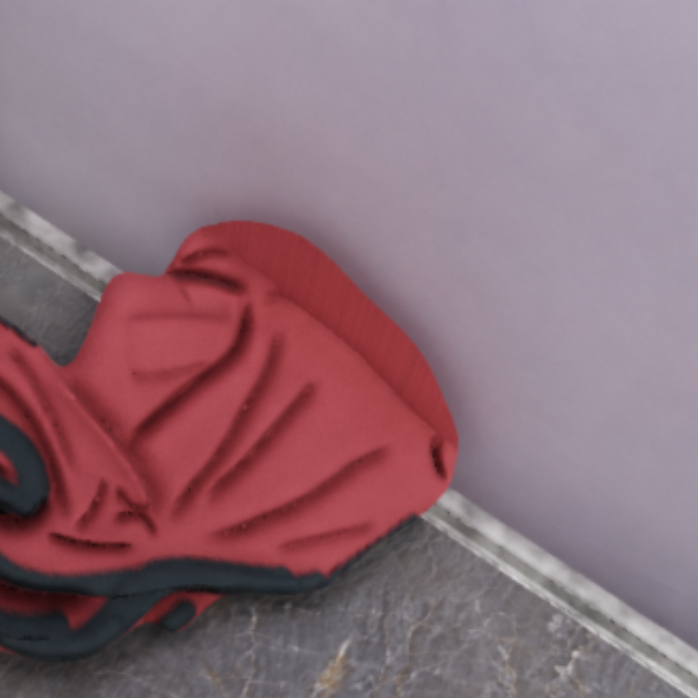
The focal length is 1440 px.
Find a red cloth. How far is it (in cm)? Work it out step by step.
Location: (170, 448)
Opposite edges: (105, 286), (205, 607)
Size in pixels = √((205 - 105)² + (607 - 286)²) = 336 px
Real size ≈ 18.5 cm
Distance from the camera = focal length × real size / size in pixels = 1440 × 18.5 / 336 = 79.3 cm
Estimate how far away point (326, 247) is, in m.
0.782
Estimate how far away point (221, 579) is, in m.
0.726
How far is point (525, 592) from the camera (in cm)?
77.6
